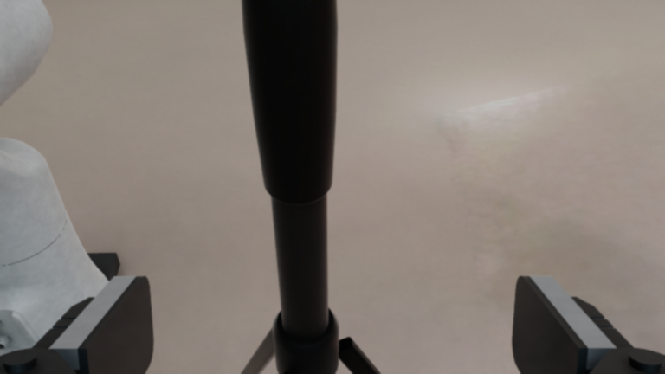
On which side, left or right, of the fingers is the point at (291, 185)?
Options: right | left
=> left
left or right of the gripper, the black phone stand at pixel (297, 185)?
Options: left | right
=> left
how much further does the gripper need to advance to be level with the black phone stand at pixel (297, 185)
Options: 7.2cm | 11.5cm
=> 11.5cm
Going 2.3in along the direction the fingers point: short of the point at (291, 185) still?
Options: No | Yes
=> Yes
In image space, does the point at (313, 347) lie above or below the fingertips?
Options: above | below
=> below
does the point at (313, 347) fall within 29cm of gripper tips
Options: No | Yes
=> Yes
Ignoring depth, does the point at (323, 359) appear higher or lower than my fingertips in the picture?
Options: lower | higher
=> lower
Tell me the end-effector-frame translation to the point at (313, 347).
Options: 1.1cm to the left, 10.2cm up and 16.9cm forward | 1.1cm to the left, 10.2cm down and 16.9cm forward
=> 1.1cm to the left, 10.2cm down and 16.9cm forward
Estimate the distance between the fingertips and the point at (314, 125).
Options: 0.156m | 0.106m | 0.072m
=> 0.106m
